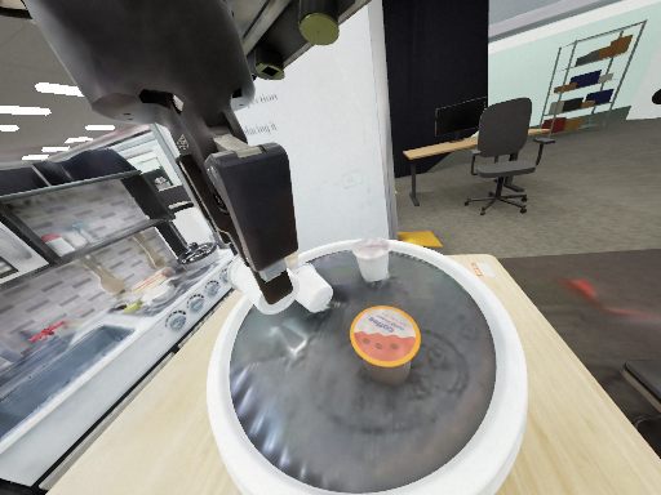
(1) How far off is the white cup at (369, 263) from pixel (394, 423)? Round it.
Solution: approximately 6 in
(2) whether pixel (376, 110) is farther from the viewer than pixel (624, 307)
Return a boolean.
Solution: false
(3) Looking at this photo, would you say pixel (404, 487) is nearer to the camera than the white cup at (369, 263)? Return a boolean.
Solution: true
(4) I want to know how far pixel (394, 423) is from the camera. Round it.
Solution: approximately 5 in
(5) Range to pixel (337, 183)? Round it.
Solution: approximately 40 in
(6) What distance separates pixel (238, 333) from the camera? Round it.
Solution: approximately 9 in
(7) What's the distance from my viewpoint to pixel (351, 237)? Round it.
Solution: approximately 46 in
